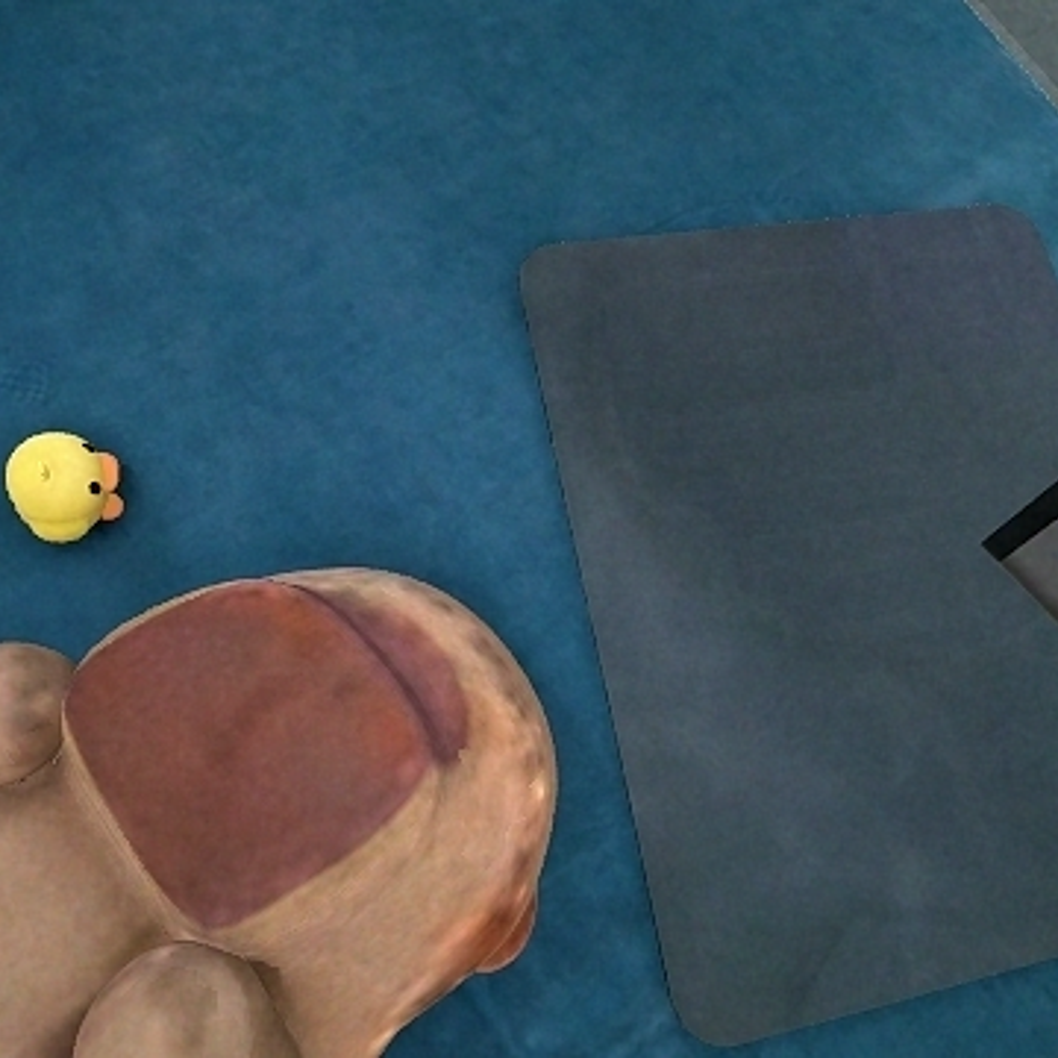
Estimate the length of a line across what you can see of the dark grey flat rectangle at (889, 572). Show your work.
Physical span ~ 29.4 cm
Opposite edges: (801, 220), (990, 975)
Span in the image = sqrt((990 - 801)**2 + (975 - 220)**2) = 778 px
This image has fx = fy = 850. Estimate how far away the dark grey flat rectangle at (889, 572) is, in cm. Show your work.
Depth = focal length * physical span / span in the image = 850 * 29.4 / 778 = 32.1 cm
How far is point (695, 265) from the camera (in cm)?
35.0
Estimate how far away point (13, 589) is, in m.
0.276
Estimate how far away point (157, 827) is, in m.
0.147
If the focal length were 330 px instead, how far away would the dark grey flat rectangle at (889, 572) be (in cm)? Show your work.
Depth = focal length * physical span / span in the image = 330 * 29.4 / 778 = 12.5 cm
